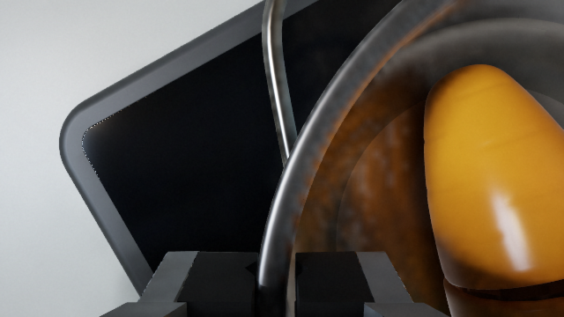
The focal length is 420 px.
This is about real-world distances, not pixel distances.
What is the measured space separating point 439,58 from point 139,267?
9.7 centimetres

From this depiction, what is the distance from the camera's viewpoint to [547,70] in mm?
108

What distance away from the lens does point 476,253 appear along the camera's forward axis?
80 millimetres

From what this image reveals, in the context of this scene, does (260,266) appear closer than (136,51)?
Yes

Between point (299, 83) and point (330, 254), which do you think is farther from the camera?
point (299, 83)

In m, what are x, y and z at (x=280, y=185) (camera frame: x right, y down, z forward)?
(0.000, 0.004, 0.057)

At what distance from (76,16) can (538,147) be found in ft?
0.381

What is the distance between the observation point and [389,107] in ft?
0.354

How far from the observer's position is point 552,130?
0.081 meters

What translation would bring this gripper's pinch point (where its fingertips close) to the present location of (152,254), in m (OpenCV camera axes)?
(-0.034, 0.004, 0.041)

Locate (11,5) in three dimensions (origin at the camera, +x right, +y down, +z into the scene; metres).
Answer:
(-0.074, -0.042, 0.114)

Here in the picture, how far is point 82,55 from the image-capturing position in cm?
11.5

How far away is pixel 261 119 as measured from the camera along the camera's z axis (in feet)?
0.366

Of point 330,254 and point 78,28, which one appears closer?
point 330,254

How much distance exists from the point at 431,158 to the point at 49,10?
0.107m

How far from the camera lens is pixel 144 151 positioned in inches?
4.41

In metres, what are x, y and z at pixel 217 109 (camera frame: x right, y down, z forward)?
(-0.017, -0.013, 0.111)

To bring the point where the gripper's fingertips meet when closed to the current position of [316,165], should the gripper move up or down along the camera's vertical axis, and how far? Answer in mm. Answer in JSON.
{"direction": "up", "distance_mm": 21}

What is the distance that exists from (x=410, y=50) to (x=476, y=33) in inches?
0.68

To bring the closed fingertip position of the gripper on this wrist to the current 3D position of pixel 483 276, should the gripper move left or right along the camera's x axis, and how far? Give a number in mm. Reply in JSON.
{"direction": "right", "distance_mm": 39}

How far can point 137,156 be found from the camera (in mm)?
112

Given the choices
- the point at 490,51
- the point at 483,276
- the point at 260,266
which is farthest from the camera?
the point at 490,51

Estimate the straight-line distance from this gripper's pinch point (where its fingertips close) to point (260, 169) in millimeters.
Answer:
44

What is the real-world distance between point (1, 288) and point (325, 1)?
121 mm

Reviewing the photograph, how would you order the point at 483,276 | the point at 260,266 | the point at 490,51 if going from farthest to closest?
the point at 490,51 > the point at 483,276 > the point at 260,266

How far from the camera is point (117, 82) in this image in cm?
11.3
